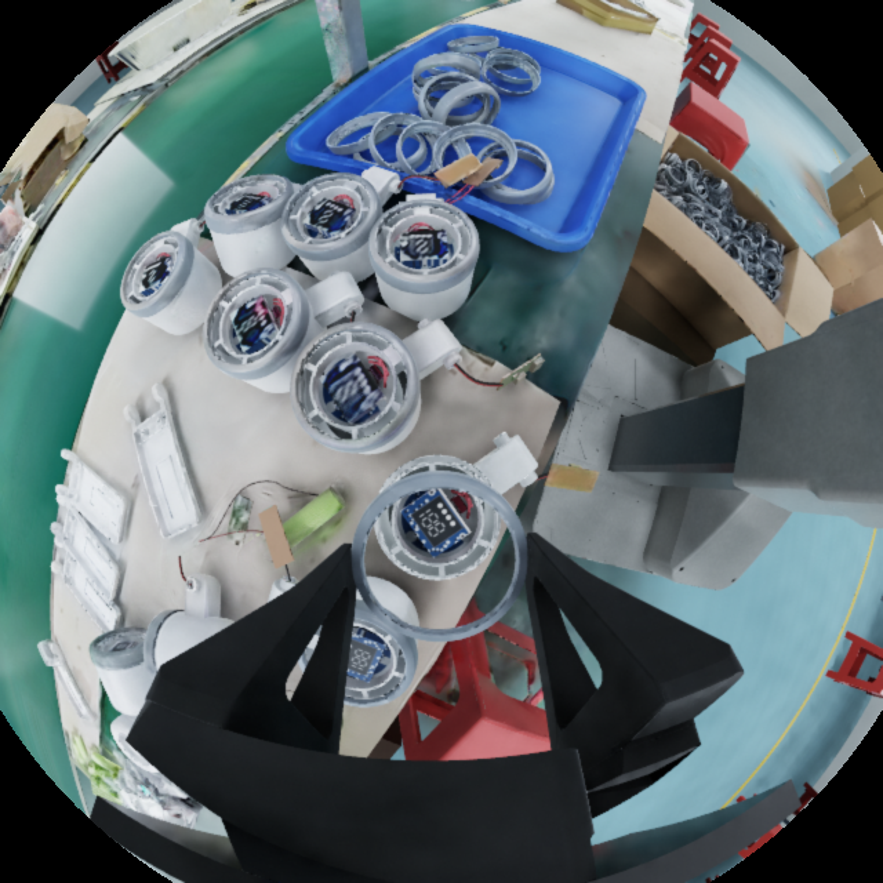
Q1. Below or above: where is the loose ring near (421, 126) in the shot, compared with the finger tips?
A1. above

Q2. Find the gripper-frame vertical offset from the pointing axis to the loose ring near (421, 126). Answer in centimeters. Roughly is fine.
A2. up: 21

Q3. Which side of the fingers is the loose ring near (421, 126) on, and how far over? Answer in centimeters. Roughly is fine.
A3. left: 1

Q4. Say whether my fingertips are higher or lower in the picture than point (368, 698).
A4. higher

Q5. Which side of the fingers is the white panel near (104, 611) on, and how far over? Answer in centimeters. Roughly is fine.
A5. left: 29

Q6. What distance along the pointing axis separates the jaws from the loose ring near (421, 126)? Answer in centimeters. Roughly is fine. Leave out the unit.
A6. 19

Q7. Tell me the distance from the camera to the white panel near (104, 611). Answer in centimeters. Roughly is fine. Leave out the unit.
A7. 18

